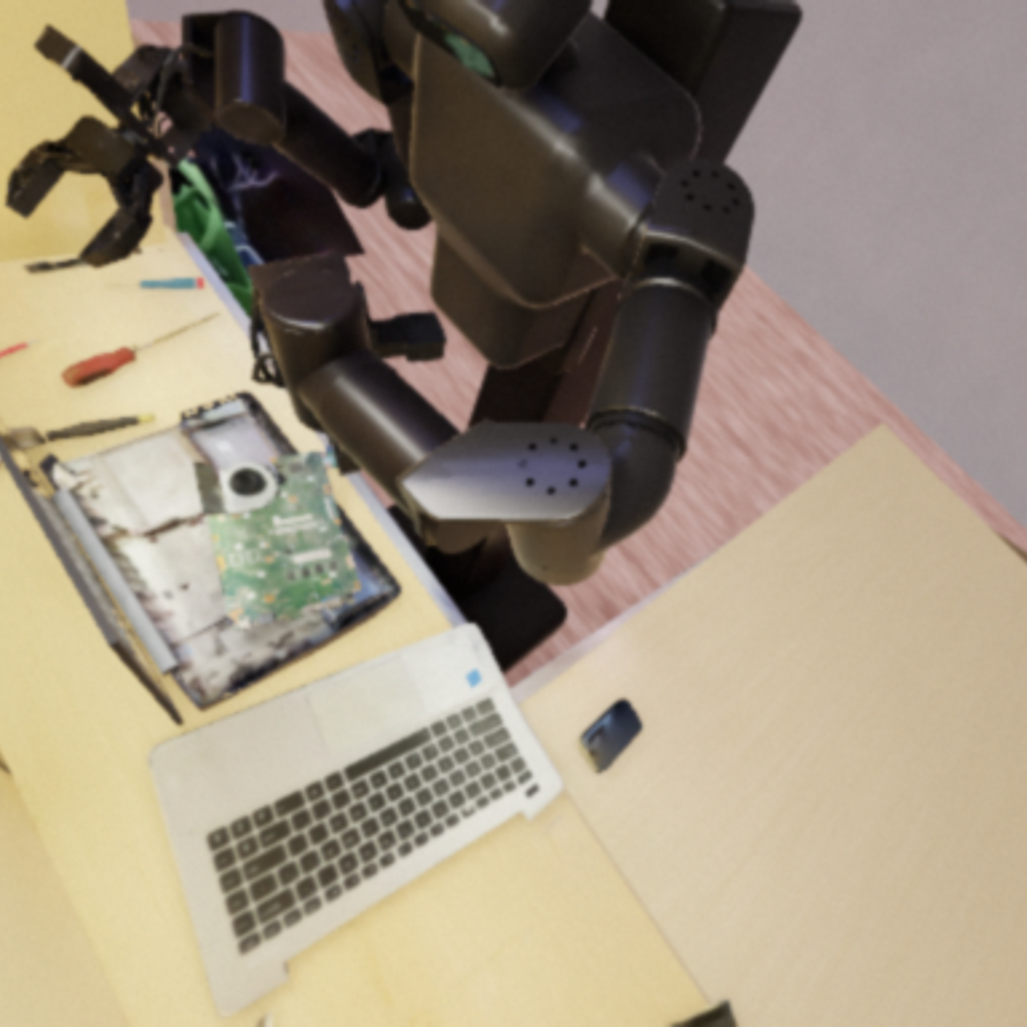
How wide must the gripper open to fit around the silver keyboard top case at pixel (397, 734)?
229mm

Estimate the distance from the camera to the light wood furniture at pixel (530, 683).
790mm

